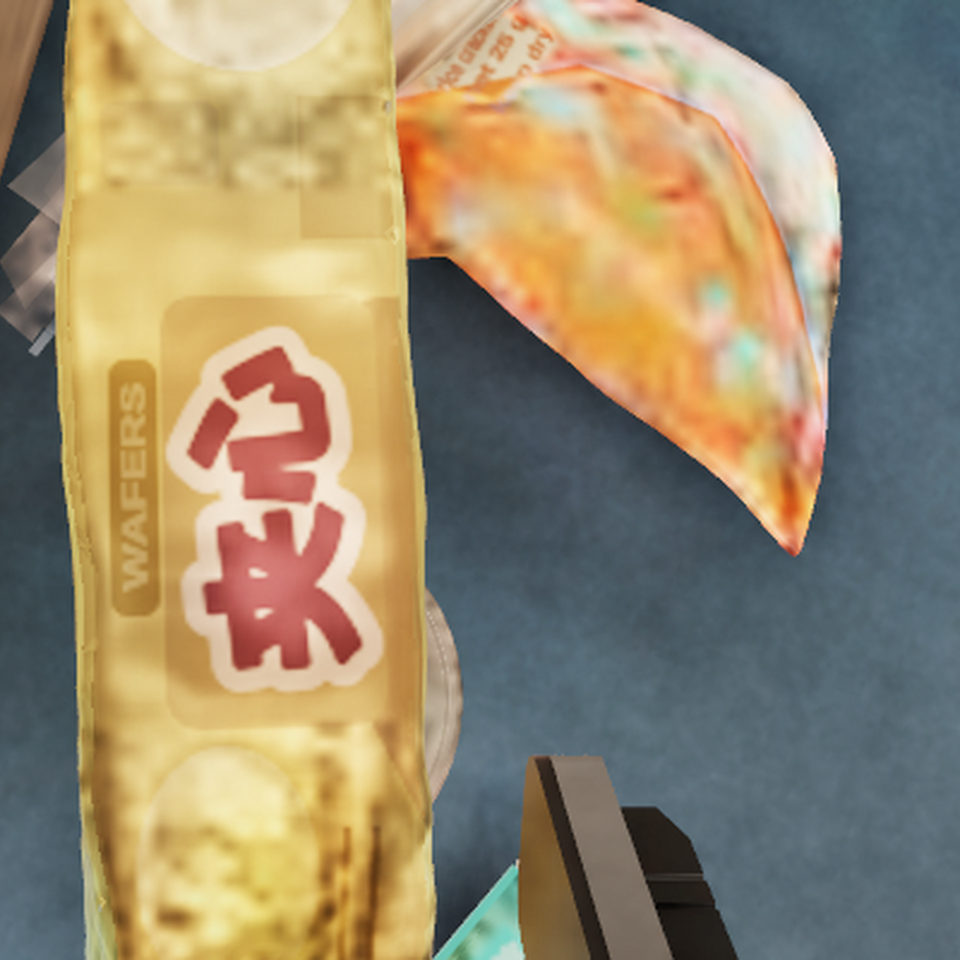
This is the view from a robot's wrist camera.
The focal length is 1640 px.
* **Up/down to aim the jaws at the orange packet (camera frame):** up
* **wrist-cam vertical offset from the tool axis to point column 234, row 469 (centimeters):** up 1.9
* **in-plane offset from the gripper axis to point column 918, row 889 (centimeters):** right 11.8, down 8.5
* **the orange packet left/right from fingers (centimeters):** right 7.5
